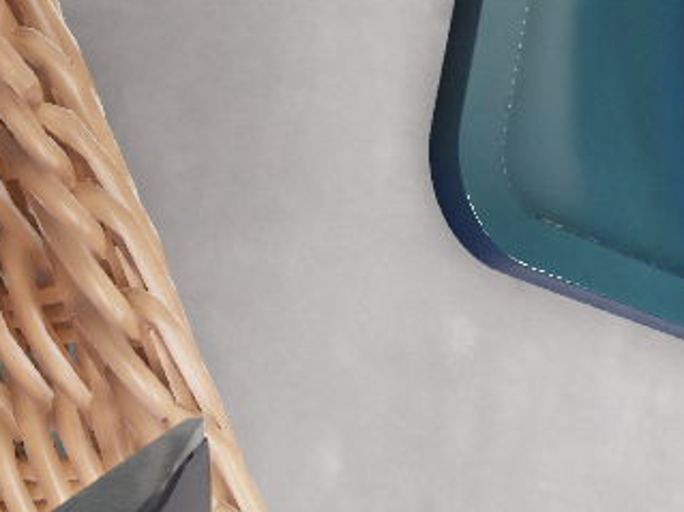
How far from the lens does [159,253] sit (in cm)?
20.5

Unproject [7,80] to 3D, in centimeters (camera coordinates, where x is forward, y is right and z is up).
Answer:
(19.5, -4.1, 2.2)

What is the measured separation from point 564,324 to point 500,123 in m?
0.049

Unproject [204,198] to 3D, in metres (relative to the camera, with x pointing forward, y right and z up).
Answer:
(0.281, -0.025, 0.010)

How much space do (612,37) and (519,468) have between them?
3.82 inches

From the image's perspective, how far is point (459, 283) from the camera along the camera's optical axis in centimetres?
31.3

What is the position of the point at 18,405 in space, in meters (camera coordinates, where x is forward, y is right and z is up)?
(0.209, -0.043, -0.020)

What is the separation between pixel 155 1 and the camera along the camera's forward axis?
0.914ft

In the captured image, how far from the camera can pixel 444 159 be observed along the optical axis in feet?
1.006

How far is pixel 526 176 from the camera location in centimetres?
31.8

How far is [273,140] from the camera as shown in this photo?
0.290m

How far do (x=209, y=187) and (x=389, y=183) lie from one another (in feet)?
0.133

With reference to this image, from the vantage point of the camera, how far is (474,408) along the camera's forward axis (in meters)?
0.313

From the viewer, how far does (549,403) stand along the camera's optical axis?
0.325 meters

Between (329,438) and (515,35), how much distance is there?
9.1 centimetres

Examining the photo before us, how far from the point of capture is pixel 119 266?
0.204 m
